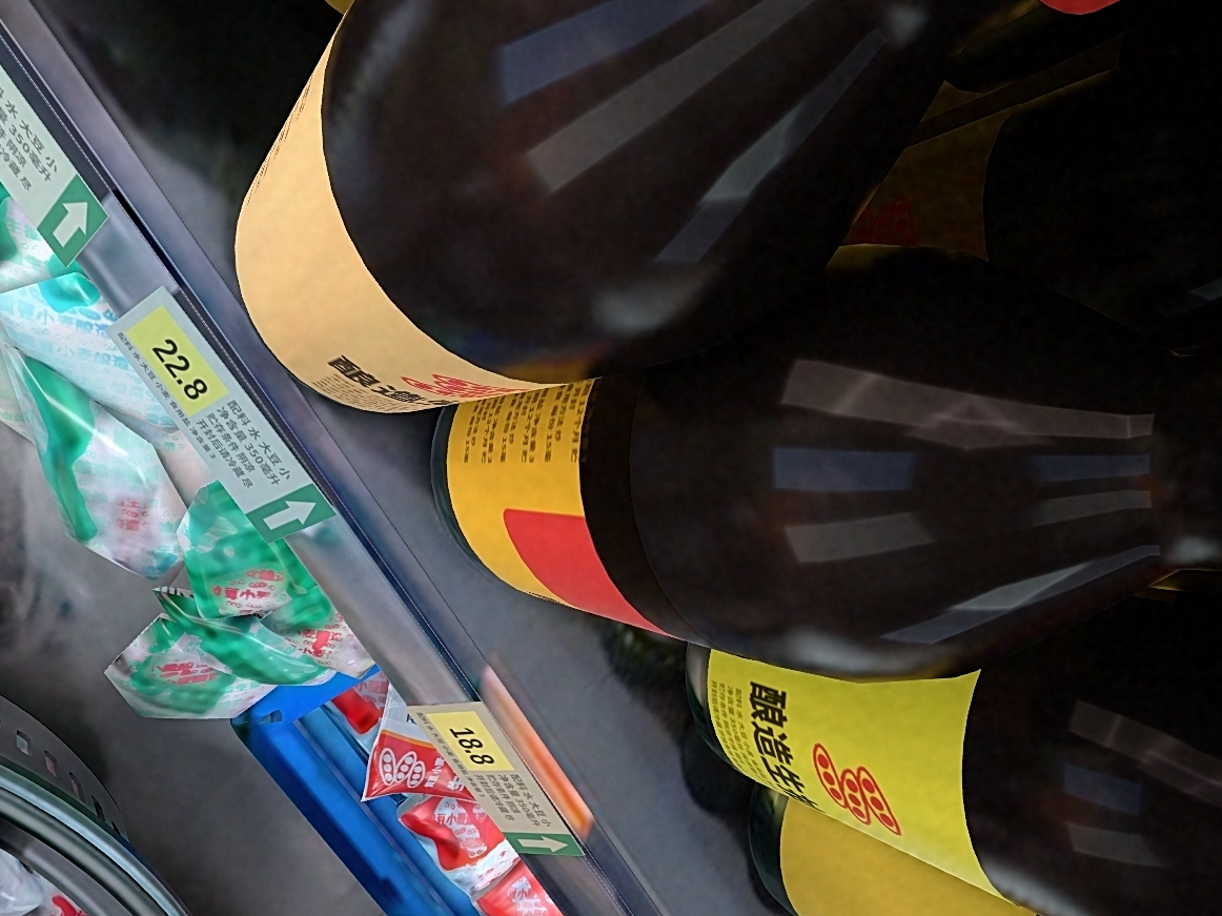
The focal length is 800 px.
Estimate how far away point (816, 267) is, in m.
0.159
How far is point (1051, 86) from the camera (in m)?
0.369
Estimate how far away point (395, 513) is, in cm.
33.8
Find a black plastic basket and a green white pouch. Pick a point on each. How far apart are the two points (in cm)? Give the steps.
Black plastic basket: pixel (69, 830), depth ≈ 32.0 cm
Green white pouch: pixel (127, 493), depth ≈ 43.5 cm
Difference across the image ≈ 13.5 cm
Depth difference = 43.5 − 32.0 = 11.5 cm
Straight-line distance = √(difference across the image² + depth difference²) = √(13.5² + 11.5²) = 17.7 cm
